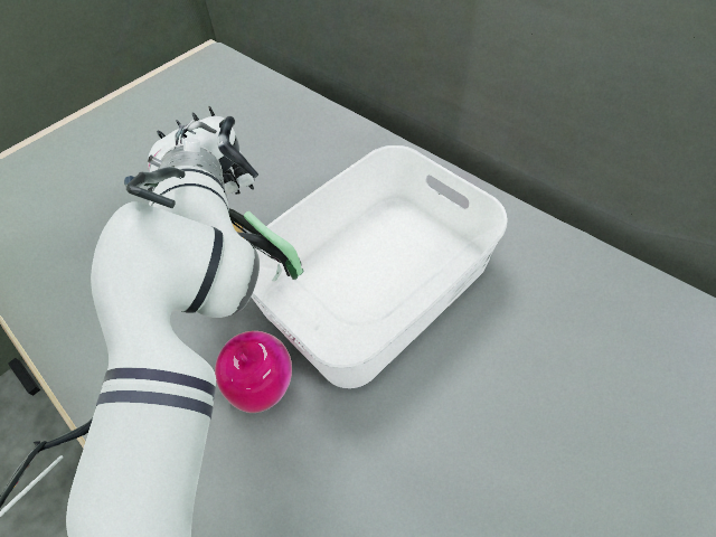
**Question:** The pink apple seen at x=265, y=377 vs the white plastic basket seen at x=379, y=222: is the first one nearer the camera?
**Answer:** yes

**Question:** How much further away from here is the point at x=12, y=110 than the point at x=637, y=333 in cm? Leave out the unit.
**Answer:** 56.1

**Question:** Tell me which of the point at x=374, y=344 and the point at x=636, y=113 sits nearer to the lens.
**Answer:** point at x=374, y=344

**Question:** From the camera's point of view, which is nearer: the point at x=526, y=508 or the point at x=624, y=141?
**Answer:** point at x=526, y=508

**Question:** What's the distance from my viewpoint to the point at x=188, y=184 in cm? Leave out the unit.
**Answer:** 34.3

